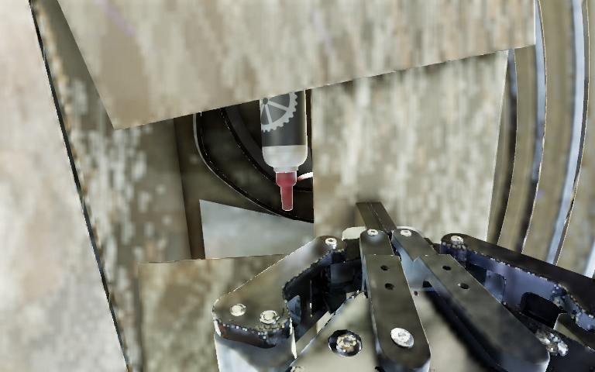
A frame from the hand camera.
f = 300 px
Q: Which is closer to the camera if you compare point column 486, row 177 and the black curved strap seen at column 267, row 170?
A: Point column 486, row 177
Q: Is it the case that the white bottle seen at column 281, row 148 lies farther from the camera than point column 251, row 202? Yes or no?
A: No
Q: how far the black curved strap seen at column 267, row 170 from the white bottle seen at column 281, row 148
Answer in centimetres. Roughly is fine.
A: 3 cm
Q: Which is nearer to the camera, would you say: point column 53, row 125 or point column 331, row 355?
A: Point column 331, row 355
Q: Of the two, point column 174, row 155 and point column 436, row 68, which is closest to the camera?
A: Point column 436, row 68
